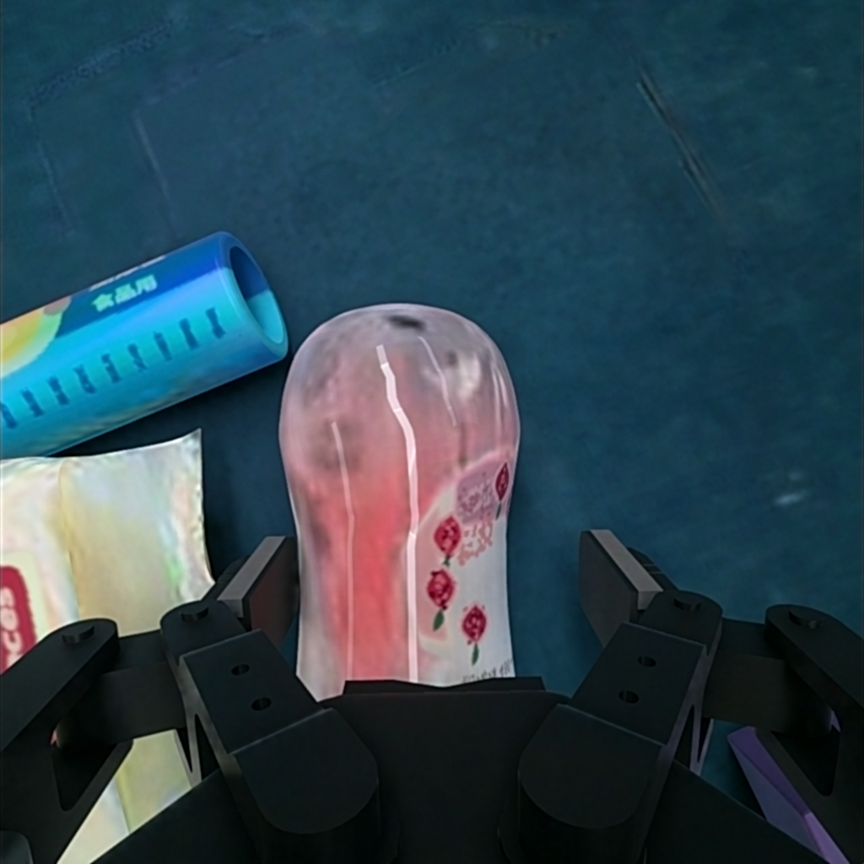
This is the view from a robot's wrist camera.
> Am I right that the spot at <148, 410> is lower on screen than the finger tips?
No.
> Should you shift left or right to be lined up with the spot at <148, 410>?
Left, I think.
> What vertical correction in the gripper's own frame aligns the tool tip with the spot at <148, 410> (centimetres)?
Move the gripper 3.7cm up.
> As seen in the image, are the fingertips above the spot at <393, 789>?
Yes.
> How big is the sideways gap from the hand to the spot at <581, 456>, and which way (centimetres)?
5.0cm right, approximately.
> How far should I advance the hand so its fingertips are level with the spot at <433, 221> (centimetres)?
The spot at <433, 221>: 7.2cm.
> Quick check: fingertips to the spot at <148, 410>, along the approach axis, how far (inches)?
1.6in or so.
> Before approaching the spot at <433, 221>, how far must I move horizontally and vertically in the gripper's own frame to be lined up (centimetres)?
Move the gripper 0.1cm left and 10.3cm up.
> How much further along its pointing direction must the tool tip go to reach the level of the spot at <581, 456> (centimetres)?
I'd say 3.9cm.
